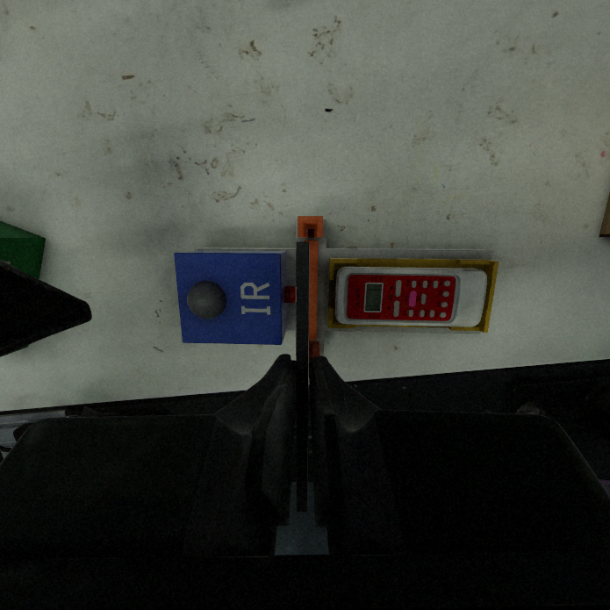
Q: Could you work out the distance between the blue box near (251, 281) and the pane near (303, 301) (mm)?
A: Just about 133 mm.
Q: What's the distance between the point at (572, 306) and the point at (319, 138) (mm)?
A: Best guess: 325 mm.
Q: between the point at (572, 306) and the pane near (303, 301) which is further from camera
A: I think the point at (572, 306).
Q: Give me the direct distance from the point at (59, 325) to the point at (128, 3). Use mm.
A: 310 mm or so.
Q: What distance is there between the point at (212, 381) and the point at (25, 469) (mm)?
A: 338 mm
Q: Need the closer of the blue box near (251, 281) and the point at (59, 325) to the camera.
A: The point at (59, 325), it seems.
Q: Let me know the depth of the point at (128, 3). Use mm.
A: Around 260 mm.
Q: depth from camera for the point at (430, 203)
Use mm.
A: 292 mm.
